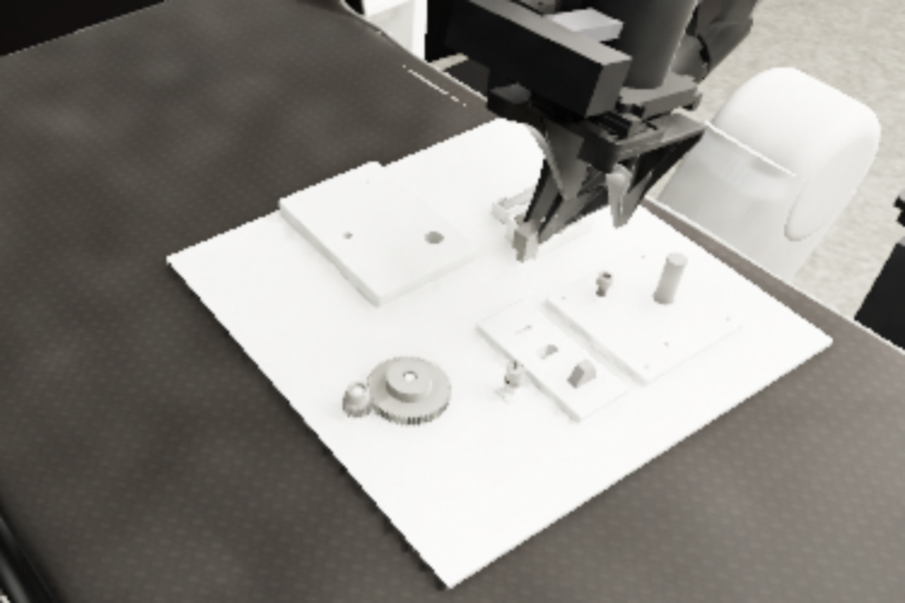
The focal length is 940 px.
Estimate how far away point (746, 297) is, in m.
0.76
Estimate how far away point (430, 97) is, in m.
0.97
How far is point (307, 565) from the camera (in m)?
0.61
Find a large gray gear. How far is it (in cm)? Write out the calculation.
Position in the image: (399, 396)
Endpoints: (409, 357), (409, 426)
Apparent size = 426 − 357 = 69 px
Actual size ≈ 5.3 cm
Depth = focal length × actual size / apparent size = 940 × 5.3 / 69 = 72.2 cm
